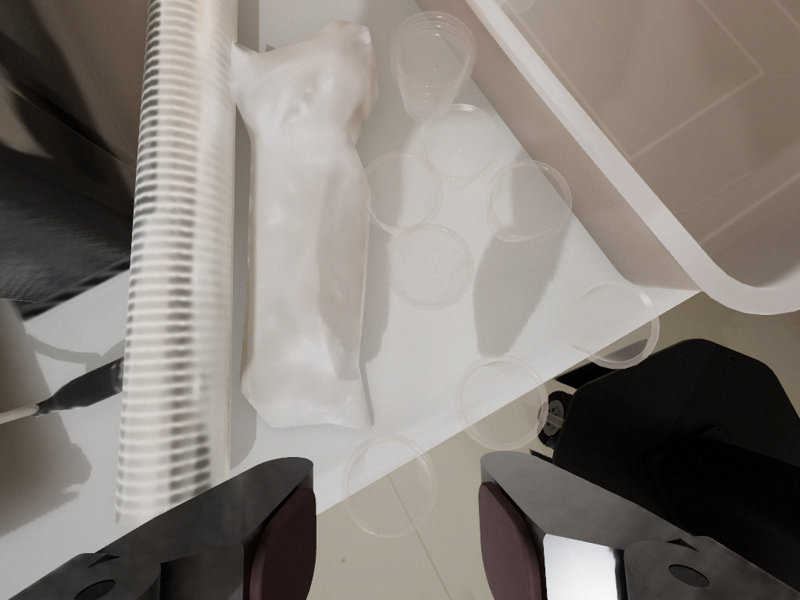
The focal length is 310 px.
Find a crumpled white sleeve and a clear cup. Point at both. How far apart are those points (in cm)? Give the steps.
Crumpled white sleeve: at (298, 291), depth ≈ 17.0 cm
Clear cup: at (394, 487), depth ≈ 17.2 cm
Gap in the image plane ≈ 12.1 cm
Depth gap = 17.2 - 17.0 = 0.2 cm
Distance = √(gap in the image plane² + depth gap²) = √(12.1² + 0.2²) = 12.1 cm
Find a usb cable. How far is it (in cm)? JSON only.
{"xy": [68, 394], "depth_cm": 15.3}
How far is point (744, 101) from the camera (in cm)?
20.1
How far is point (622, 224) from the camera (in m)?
0.16
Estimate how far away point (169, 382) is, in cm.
13.7
